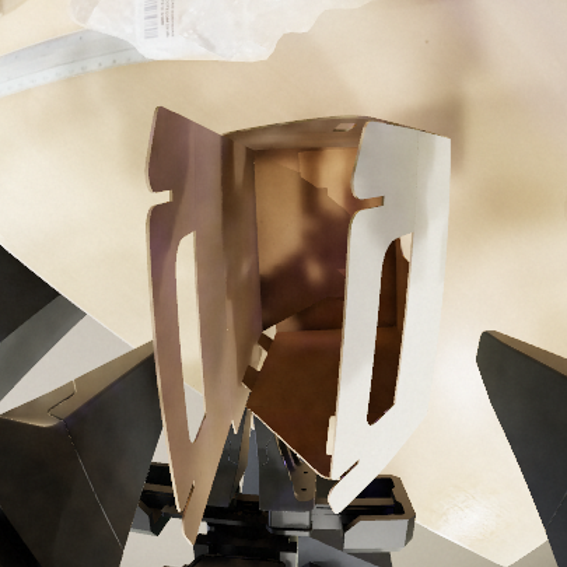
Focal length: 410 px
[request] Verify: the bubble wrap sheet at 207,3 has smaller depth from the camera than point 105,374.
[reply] Nope
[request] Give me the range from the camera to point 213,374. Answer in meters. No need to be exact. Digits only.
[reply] 0.13
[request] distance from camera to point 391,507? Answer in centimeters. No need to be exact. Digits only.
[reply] 21
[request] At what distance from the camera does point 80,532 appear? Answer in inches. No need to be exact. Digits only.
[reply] 2
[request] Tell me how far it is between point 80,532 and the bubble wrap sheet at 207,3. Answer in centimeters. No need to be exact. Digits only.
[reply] 25
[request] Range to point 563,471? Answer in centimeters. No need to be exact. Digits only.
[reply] 7
